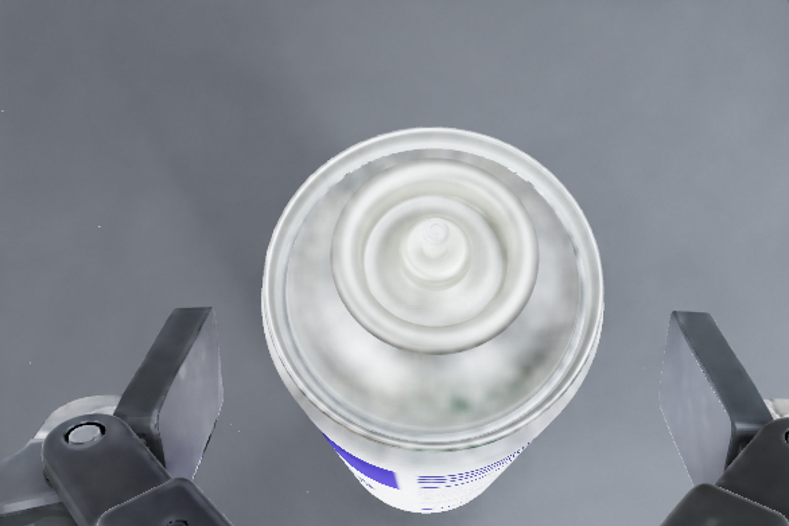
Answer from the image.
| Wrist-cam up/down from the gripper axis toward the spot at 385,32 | Up |
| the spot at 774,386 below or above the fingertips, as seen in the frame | Below |
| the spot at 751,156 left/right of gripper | Right |
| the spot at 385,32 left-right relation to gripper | Left |
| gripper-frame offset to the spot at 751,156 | Right by 12.8 cm / down by 2.0 cm / forward by 17.1 cm |
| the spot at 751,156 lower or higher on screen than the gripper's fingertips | Higher |
